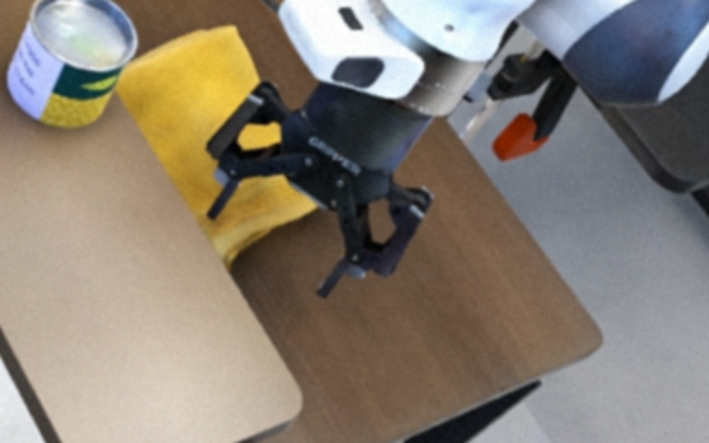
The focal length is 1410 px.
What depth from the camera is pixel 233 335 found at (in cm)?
80.3

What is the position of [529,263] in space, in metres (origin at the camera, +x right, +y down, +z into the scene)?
(0.142, 0.034, 1.157)

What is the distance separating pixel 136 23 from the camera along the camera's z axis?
1.112 meters

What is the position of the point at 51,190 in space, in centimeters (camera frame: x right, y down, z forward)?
(-17.5, -1.7, 80.4)

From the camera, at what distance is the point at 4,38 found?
857 mm

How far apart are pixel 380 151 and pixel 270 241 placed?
6.81 inches

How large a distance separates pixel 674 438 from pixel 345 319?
4.139 ft

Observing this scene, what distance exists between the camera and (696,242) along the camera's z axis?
2.487m

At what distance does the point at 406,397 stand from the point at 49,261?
1.081 feet

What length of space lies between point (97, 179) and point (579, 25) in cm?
31.0

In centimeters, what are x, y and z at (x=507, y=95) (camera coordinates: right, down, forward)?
(13.9, -11.5, 128.8)

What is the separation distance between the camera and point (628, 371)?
2.207 meters

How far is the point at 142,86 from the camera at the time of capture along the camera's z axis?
1029 mm

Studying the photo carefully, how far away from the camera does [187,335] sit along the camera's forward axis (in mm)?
788

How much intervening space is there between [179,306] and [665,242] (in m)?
1.765

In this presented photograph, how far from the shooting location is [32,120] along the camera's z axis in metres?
0.829

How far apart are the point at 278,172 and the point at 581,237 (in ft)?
4.854

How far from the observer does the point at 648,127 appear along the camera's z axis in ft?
4.046
